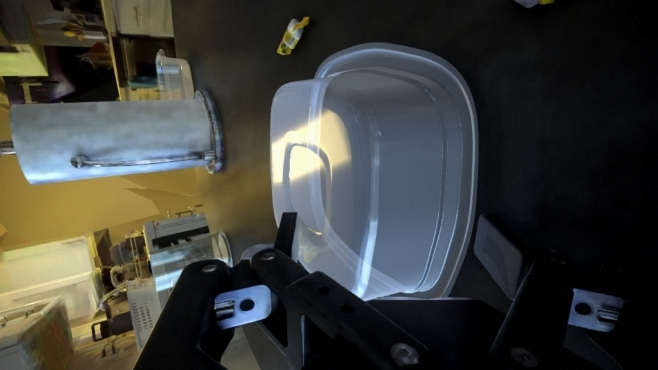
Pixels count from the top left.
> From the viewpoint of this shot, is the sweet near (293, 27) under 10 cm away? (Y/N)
N.
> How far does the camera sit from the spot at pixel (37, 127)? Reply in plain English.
I'd estimate 49 cm.
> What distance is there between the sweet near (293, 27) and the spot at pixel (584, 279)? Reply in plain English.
It's about 27 cm.
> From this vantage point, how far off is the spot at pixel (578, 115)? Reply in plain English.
The spot at pixel (578, 115) sits about 13 cm away.
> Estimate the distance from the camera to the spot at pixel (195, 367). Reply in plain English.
Maybe 7 cm.
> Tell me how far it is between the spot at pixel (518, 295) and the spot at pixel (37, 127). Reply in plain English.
It's about 64 cm.
